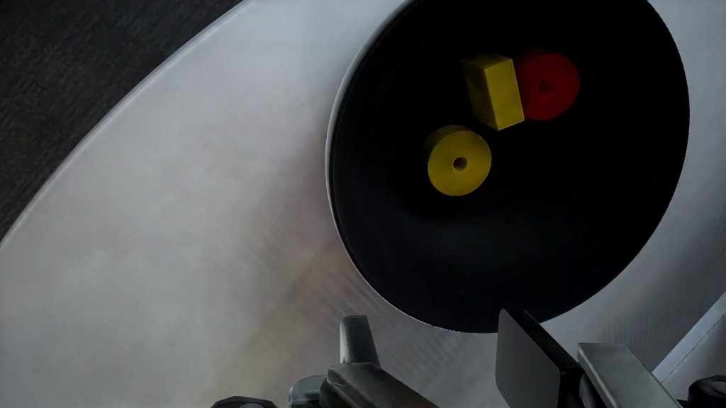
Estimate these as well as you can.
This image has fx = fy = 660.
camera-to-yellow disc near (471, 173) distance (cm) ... 34.2
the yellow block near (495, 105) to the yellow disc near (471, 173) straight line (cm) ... 4.1
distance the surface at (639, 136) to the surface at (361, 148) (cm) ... 13.9
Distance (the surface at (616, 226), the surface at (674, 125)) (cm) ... 5.8
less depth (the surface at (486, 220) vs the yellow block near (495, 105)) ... yellow block near (495, 105)
